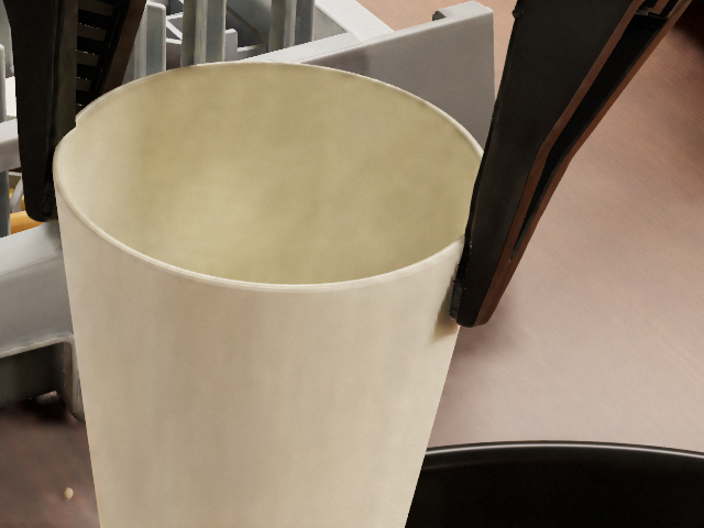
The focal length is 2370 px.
In this image, the depth of the spot at pixel (x=699, y=260) is roughly 783 mm.
The segment joining the spot at pixel (x=415, y=288) and the spot at pixel (x=13, y=48) has a length of 81 mm.
The z-distance from the camera to the spot at pixel (x=457, y=356) is 730 mm.
The spot at pixel (x=13, y=48) sits 404 mm from the camera.
